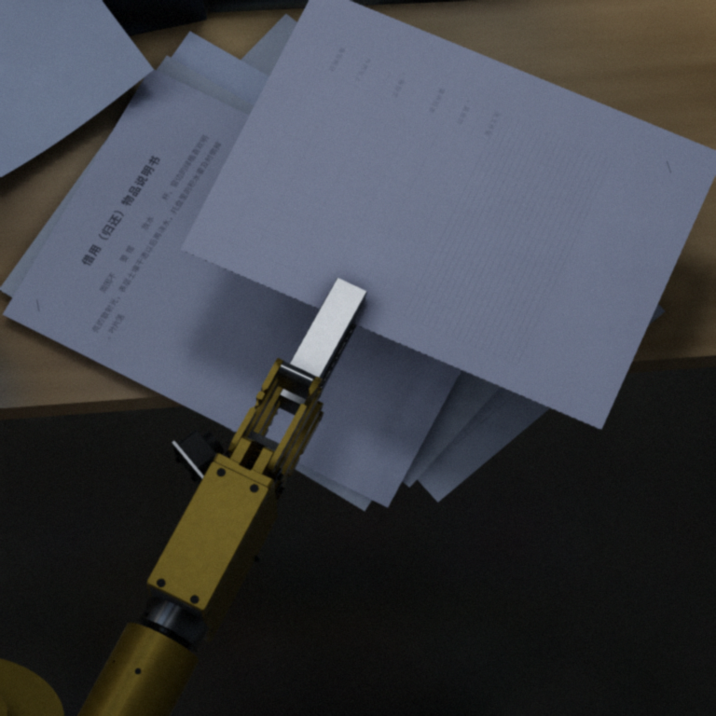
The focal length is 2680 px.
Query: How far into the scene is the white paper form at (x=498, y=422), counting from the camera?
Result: about 1.82 m
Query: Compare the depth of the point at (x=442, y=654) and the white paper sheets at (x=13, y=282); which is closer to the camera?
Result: the white paper sheets at (x=13, y=282)
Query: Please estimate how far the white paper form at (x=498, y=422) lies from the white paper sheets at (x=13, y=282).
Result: about 0.35 m
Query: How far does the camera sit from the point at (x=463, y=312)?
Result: about 1.73 m
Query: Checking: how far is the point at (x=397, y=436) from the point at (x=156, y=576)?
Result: about 0.25 m
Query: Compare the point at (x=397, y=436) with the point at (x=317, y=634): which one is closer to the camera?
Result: the point at (x=397, y=436)
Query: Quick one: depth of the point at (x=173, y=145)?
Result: about 1.88 m
